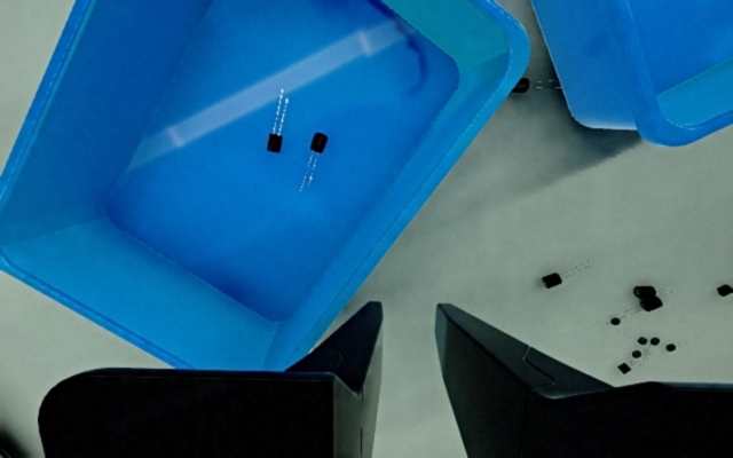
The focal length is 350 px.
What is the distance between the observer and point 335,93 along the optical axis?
0.161 meters

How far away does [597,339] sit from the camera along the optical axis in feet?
0.643

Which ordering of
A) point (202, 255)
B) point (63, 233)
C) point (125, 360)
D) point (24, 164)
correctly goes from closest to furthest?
point (24, 164)
point (63, 233)
point (202, 255)
point (125, 360)

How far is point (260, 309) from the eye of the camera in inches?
7.49

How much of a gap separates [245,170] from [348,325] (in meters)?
0.115

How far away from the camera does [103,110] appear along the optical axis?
0.136 m

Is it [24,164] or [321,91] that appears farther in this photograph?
[321,91]

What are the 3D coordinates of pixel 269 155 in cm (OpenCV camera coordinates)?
(-4.6, -3.5, 16.8)

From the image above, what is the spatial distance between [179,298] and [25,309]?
0.105 m

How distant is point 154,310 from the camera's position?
0.151 m

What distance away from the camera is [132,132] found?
0.159 m

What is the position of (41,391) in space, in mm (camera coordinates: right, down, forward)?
(-192, 96, 209)

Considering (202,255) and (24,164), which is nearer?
(24,164)

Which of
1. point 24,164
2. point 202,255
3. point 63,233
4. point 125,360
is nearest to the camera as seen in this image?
point 24,164

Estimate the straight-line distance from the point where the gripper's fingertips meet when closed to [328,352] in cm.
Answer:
4.5

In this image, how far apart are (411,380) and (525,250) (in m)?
0.097

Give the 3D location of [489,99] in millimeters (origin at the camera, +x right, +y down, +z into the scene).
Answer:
(39, -41, 111)

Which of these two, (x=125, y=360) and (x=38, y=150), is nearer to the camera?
(x=38, y=150)

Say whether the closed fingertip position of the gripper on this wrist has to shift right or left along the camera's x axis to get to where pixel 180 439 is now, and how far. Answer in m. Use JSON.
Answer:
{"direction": "left", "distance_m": 0.031}

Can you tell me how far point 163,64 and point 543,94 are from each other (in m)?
0.167

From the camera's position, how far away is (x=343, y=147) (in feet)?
0.548

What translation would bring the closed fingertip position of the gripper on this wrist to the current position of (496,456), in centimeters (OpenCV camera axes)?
(1.1, 1.5, -4.2)

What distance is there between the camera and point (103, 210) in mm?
174

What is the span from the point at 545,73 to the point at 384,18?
0.076 metres

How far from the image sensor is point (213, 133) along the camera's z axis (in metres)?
0.166

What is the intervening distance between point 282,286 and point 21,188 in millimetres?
109

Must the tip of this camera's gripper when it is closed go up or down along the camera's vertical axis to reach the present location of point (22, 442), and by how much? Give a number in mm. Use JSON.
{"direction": "down", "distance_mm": 105}
